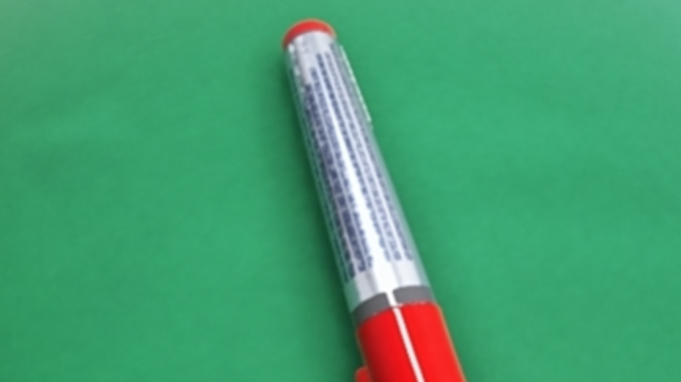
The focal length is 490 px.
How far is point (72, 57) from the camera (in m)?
0.15
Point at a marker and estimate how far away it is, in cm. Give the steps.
Location: (348, 198)
Endpoints: (314, 181), (383, 158)
Size in the image = sqrt((383 - 314)^2 + (181 - 158)^2) = 73 px
Physical size ≈ 1.6 cm
Depth = focal length * physical size / size in the image = 490 * 1.6 / 73 = 10.7 cm
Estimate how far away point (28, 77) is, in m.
0.15
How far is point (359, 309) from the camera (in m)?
0.09
